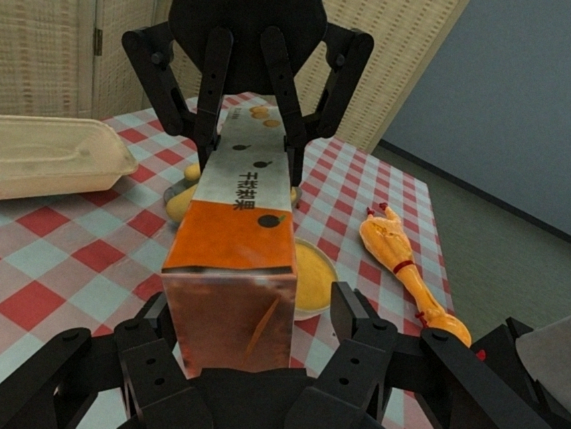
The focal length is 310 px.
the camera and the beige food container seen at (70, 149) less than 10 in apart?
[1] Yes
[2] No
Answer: 2
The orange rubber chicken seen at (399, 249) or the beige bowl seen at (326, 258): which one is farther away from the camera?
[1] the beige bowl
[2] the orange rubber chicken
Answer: 2
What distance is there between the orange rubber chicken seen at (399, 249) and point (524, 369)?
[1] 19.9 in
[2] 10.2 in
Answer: 2
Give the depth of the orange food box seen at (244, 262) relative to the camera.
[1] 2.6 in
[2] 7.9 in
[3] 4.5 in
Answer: 3
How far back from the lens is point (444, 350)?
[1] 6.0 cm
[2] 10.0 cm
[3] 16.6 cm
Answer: 2
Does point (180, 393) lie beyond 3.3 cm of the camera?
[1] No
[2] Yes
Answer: 2
